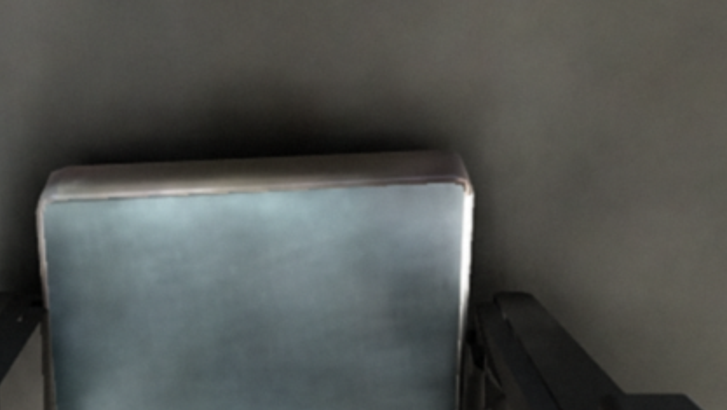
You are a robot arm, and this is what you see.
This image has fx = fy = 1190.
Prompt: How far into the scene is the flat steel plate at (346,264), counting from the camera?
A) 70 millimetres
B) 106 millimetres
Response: B)

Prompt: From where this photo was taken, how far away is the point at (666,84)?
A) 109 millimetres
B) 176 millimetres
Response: A)

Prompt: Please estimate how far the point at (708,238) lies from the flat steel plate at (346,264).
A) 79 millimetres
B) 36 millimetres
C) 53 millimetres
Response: B)

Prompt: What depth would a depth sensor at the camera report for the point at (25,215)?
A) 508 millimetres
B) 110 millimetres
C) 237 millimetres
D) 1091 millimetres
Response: B)

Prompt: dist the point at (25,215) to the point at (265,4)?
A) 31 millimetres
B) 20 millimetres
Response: A)

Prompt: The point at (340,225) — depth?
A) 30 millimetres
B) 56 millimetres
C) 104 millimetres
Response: C)

